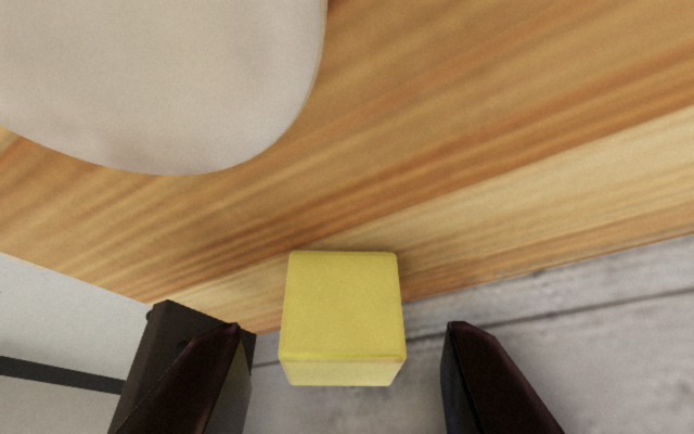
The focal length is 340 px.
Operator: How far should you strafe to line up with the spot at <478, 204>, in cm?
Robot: I'd say 3.2 cm to the right.
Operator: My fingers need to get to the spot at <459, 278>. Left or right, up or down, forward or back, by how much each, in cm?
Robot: You'd move 3.7 cm to the right, 0.5 cm up and 2.3 cm forward.
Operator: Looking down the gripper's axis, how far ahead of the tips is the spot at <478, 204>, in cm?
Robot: 0.8 cm more.
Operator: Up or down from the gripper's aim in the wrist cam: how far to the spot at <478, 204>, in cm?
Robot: It's 3.9 cm up.
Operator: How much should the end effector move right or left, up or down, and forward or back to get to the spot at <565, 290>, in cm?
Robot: Looks like 6.5 cm to the right, 0.9 cm up and 1.3 cm forward.
